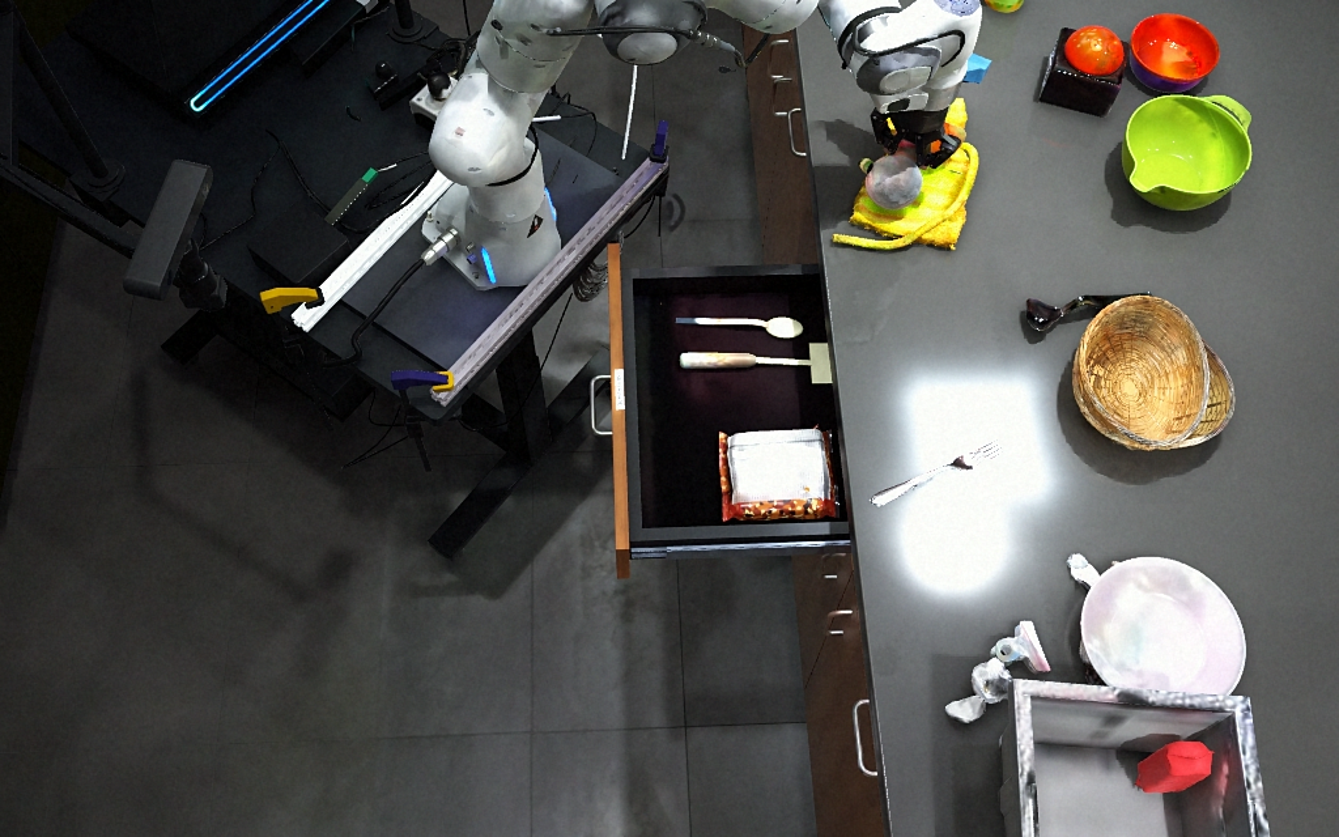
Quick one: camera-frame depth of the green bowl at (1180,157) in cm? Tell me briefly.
Maybe 207 cm.
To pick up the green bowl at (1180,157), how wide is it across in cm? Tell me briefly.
19 cm, roughly.
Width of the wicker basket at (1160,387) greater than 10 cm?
Yep.
